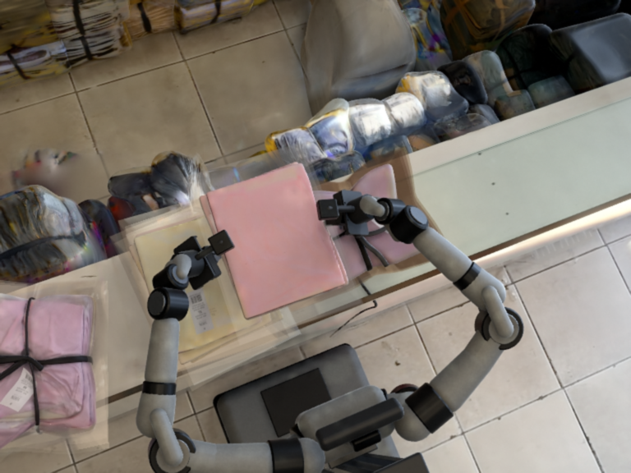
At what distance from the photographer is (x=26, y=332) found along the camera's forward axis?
5.466ft

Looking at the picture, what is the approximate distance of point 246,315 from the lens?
64.49 inches

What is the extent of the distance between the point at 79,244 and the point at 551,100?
1.445 meters

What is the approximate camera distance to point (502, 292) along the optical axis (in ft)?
5.046

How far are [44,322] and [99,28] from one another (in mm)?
1277

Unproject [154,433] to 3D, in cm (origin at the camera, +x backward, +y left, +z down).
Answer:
(-139.6, 29.9, 36.6)

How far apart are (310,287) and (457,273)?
0.331 m

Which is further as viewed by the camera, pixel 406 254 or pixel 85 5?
pixel 85 5

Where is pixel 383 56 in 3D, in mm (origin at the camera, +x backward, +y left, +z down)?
(-2483, -224, -597)

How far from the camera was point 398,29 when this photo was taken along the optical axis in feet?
8.259

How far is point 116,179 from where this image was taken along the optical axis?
2112 mm

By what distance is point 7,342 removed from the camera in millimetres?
1656

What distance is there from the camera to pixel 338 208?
1.614 meters

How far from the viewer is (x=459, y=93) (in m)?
2.271

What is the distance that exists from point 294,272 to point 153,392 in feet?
1.394

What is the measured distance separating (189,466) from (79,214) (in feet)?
2.987

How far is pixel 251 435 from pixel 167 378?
92.6cm

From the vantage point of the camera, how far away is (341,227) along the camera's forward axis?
1.791 m

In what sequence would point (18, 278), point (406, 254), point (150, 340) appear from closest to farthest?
point (150, 340) < point (406, 254) < point (18, 278)

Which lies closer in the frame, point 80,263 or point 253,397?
point 80,263

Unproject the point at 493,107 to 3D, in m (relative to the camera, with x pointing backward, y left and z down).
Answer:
(-2.326, -0.552, -0.399)

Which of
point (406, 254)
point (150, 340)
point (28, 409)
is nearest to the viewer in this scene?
point (150, 340)

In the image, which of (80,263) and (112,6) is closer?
(80,263)
